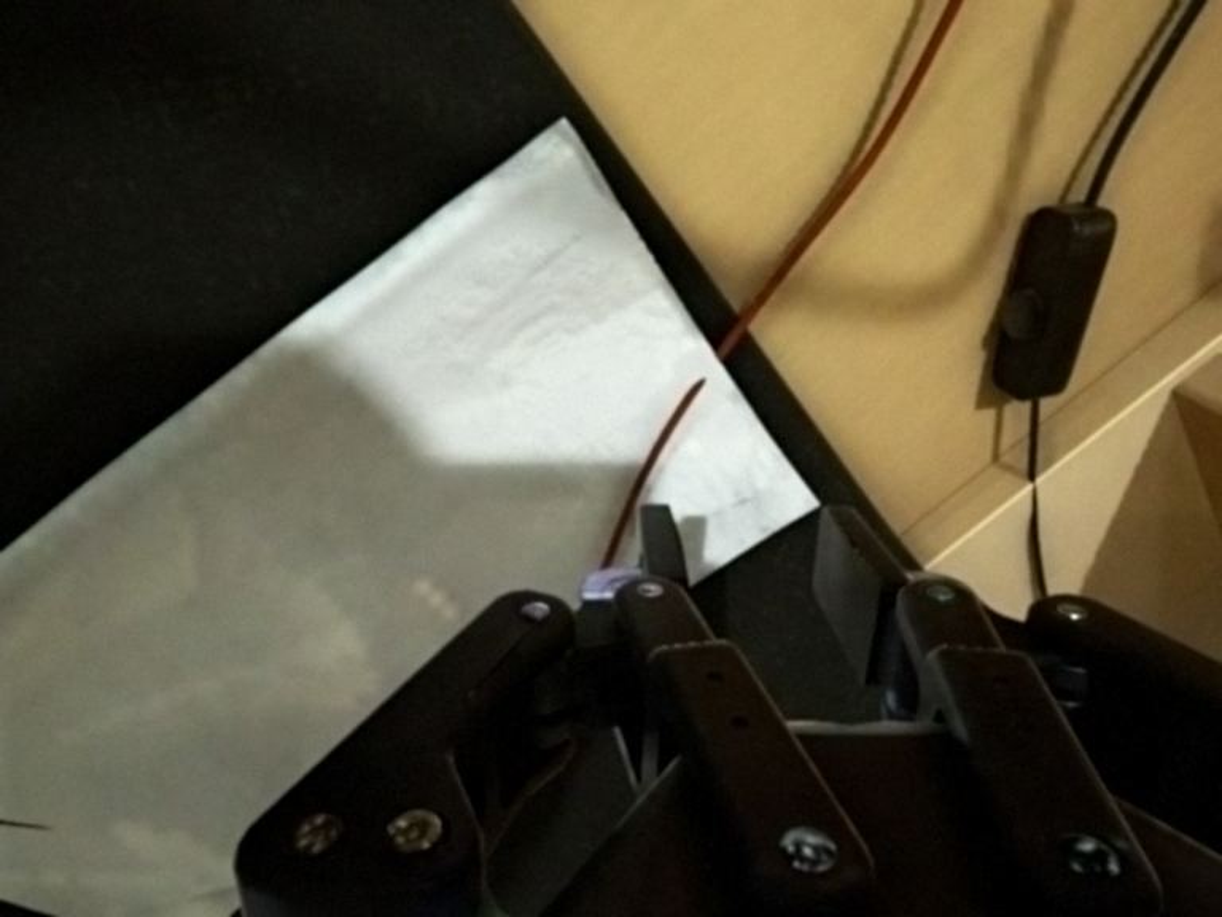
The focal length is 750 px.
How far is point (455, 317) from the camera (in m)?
0.18
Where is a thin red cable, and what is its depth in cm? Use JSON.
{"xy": [942, 23], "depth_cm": 17.2}
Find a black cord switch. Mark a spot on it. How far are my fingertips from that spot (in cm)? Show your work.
Where the fingertips would meet: pixel (741, 543), depth ≈ 17.0 cm
Black cord switch: pixel (1057, 263), depth ≈ 21.6 cm
Forward = object depth - fingertip depth = 21.6 - 17.0 = 4.6 cm
Right of the fingertips ≈ 9.9 cm
Down from the fingertips ≈ -7.5 cm
Total distance = √(forward² + right² + down²) = √(4.6² + 9.9² + (-7.5)²) = 13.2 cm
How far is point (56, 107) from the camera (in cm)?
14.7
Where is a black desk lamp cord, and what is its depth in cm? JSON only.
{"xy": [1157, 69], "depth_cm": 20.0}
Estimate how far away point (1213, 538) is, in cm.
31.3
